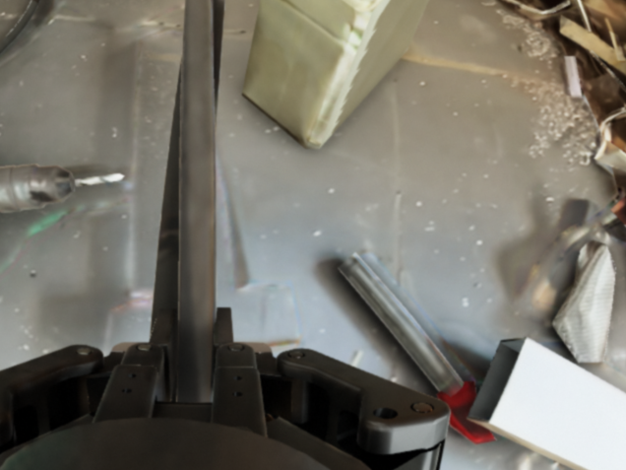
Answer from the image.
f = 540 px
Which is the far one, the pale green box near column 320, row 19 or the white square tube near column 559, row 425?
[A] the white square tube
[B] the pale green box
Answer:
[A] the white square tube
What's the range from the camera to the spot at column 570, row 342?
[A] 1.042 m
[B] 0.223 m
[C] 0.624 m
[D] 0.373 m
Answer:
[D] 0.373 m
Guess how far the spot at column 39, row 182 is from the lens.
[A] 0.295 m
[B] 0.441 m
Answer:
[A] 0.295 m
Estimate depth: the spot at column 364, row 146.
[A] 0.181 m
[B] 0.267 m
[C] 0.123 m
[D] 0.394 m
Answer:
[D] 0.394 m
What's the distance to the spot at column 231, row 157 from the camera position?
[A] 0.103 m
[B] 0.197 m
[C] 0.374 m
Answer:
[C] 0.374 m
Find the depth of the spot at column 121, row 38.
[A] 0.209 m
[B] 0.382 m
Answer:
[B] 0.382 m
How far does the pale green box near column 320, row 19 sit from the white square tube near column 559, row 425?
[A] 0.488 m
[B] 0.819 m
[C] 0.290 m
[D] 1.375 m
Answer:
[C] 0.290 m
